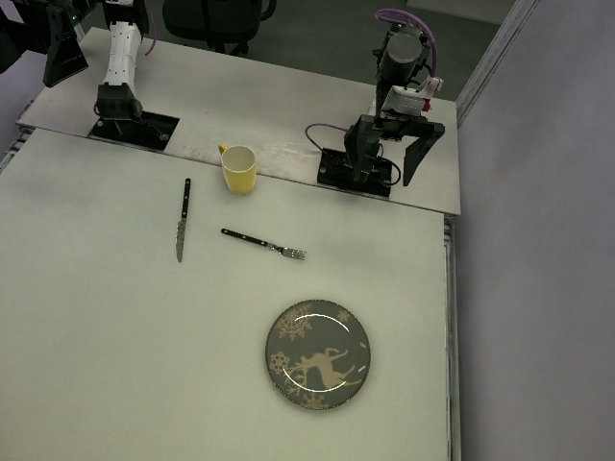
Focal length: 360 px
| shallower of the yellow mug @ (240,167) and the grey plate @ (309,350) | the grey plate |
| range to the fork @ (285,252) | 85.3 centimetres |
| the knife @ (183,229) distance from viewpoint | 85.3 centimetres |
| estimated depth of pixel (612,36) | 55.7 centimetres |
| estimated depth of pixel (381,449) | 67.9 centimetres |
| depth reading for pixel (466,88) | 110.0 centimetres |
